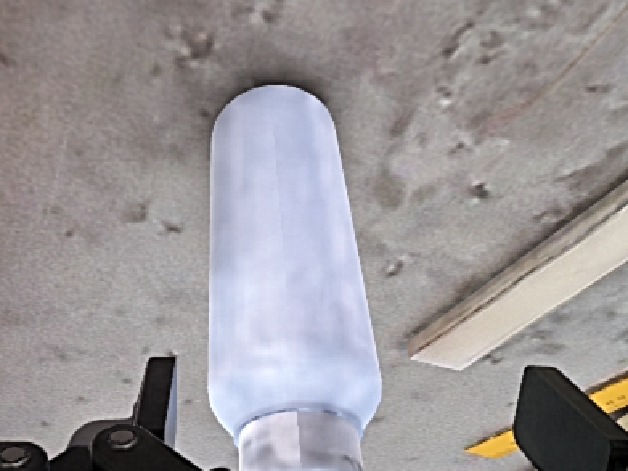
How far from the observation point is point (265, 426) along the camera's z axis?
0.17m

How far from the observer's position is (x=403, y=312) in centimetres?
40.9

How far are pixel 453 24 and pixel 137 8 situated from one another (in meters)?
0.12

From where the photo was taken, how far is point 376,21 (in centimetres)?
25.6

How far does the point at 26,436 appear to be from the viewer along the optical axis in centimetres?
49.3

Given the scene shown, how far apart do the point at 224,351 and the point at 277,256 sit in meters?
0.04

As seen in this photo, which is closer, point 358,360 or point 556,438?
point 556,438

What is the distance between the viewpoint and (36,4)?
229 mm

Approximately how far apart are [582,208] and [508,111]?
0.280 ft

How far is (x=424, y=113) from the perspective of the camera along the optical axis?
293 millimetres

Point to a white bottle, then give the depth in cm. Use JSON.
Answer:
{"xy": [309, 253], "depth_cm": 20.3}

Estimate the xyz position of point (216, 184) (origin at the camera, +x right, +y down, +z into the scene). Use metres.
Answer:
(-0.039, -0.020, 0.243)

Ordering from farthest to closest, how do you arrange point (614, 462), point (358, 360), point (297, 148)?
point (297, 148) → point (358, 360) → point (614, 462)

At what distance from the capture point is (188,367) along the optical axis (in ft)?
1.43

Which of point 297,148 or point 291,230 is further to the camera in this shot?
point 297,148

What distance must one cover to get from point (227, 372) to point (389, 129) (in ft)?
0.51

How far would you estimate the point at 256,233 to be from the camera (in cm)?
20.9

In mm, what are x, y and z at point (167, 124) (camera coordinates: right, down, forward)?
(-67, -50, 278)
